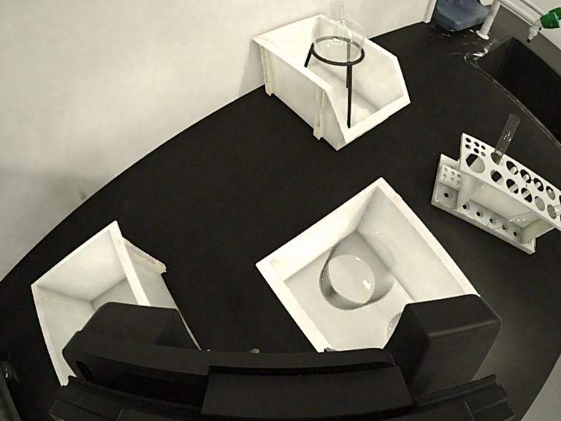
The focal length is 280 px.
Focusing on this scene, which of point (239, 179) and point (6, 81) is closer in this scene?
point (6, 81)

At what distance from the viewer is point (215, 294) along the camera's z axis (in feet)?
1.098

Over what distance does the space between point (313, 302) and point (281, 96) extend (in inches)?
13.43

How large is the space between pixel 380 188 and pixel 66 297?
1.331 ft

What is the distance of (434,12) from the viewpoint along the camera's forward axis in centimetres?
58.0

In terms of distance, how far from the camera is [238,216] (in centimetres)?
37.8

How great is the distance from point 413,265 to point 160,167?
393 millimetres

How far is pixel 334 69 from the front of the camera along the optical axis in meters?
0.480

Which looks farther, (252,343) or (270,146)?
(270,146)

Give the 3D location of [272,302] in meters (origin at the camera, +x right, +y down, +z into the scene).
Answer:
(-0.010, 0.114, 0.328)

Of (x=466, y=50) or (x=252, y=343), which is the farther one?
(x=466, y=50)

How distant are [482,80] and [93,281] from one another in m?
0.874

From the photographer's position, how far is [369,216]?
311 mm

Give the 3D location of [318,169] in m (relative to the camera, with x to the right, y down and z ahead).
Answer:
(0.057, -0.060, 0.404)

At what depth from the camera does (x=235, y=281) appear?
13.42 inches

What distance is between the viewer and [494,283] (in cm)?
31.6

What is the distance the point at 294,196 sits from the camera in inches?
15.26
